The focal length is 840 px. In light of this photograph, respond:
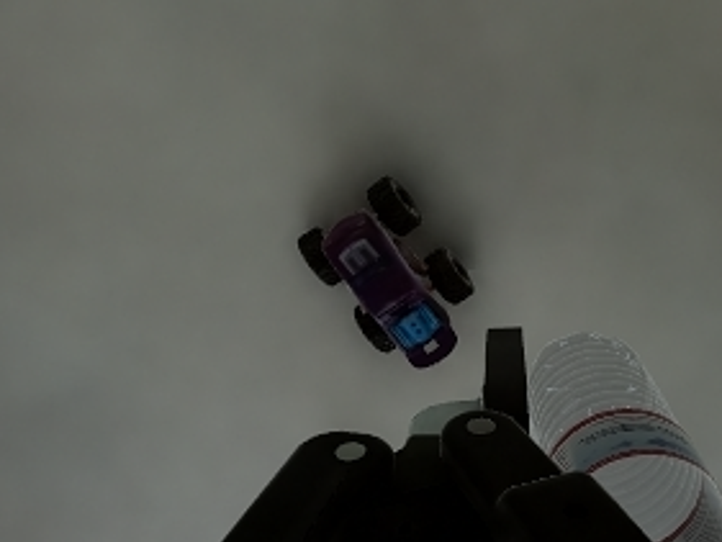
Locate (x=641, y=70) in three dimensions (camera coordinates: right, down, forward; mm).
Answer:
(128, -91, 368)

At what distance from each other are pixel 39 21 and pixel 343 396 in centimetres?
21.4

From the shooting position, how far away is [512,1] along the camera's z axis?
36.8 centimetres

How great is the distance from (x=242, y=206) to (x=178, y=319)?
65 millimetres

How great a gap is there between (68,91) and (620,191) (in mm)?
252

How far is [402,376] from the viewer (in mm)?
420

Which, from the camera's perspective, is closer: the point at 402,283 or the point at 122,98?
the point at 402,283

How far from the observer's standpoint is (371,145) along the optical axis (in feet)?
1.285

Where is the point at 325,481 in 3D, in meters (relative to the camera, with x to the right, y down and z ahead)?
(-0.004, 0.028, 0.111)

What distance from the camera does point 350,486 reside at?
10.9 cm

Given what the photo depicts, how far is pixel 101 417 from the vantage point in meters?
0.443

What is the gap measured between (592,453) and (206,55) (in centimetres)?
24.0

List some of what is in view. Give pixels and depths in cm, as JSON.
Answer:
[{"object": "toy monster truck", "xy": [376, 288], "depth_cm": 35.9}]

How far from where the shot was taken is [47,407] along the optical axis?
17.50 inches

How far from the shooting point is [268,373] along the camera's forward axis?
16.83 inches

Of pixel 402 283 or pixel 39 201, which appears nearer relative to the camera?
pixel 402 283

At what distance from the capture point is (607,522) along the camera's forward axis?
8.8 centimetres
